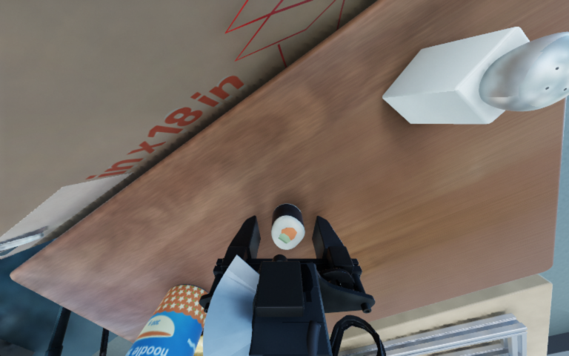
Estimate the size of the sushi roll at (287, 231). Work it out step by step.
True size ~ 4.1 cm
Opposite edges: (287, 204), (287, 249)
Size in pixels = 249 - 204 = 45 px
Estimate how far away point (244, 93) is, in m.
0.144
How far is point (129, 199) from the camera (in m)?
0.165
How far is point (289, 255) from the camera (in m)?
0.195
